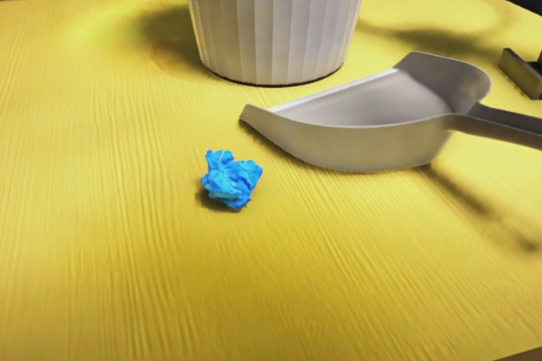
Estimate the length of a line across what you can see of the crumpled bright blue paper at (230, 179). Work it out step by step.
True size: about 3.9 cm
Edges: (208, 169), (253, 189)
Size in pixels = sqrt((253 - 208)^2 + (189 - 169)^2) = 49 px
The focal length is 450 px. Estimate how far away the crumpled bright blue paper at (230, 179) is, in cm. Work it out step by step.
Depth = focal length * true size / size in pixels = 450 * 3.9 / 49 = 35.8 cm
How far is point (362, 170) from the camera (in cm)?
38.3
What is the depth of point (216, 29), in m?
0.477
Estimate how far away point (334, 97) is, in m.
0.478
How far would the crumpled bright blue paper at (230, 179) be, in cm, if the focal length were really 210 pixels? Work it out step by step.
Depth = focal length * true size / size in pixels = 210 * 3.9 / 49 = 16.7 cm
